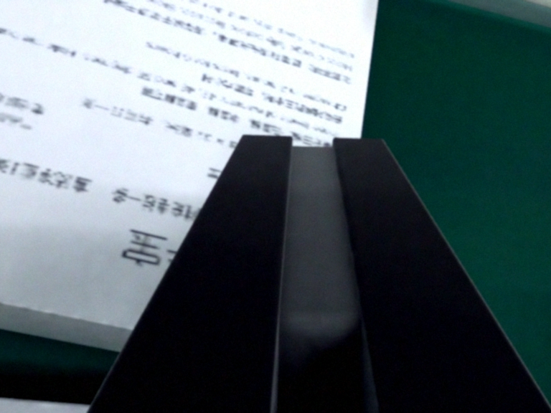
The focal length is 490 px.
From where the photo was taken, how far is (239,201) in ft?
0.143

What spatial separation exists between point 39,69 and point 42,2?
0.018m

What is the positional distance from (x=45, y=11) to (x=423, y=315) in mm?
114

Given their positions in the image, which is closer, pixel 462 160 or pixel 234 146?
pixel 234 146

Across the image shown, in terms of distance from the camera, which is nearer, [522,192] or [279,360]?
[279,360]

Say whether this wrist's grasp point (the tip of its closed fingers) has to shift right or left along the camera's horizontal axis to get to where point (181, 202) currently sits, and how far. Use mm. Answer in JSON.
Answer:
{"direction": "left", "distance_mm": 24}

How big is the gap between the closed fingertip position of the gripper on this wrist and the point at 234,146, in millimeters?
48

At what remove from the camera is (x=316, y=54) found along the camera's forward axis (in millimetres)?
126

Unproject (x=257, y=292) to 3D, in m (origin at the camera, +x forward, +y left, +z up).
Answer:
(0.031, 0.001, -0.005)

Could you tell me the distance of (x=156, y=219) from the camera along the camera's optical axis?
3.92 inches

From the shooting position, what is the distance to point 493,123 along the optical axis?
19.1 centimetres

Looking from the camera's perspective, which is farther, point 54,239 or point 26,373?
point 26,373

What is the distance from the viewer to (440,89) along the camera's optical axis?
0.628 feet

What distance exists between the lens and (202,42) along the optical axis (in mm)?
119

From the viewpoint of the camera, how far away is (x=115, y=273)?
9.4 cm

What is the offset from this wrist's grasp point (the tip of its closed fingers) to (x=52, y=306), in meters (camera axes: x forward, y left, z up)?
(0.021, 0.044, -0.014)

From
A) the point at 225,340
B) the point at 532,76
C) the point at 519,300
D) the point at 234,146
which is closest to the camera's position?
the point at 225,340

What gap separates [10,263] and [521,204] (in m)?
0.167

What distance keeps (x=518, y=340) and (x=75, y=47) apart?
155 millimetres

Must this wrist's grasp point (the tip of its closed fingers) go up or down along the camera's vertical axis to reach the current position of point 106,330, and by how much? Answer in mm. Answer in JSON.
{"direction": "down", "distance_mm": 20}

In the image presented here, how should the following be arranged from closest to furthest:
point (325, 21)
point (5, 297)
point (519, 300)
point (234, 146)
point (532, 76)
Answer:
1. point (5, 297)
2. point (234, 146)
3. point (325, 21)
4. point (519, 300)
5. point (532, 76)

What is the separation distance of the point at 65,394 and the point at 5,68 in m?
0.077

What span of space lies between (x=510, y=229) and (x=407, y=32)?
90 mm

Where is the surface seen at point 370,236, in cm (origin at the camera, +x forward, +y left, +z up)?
(3.8, -0.7, -0.2)

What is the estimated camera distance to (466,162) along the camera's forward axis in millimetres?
180

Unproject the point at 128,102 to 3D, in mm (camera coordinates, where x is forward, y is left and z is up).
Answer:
(108, 32, 23)

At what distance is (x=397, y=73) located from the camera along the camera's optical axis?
189 mm
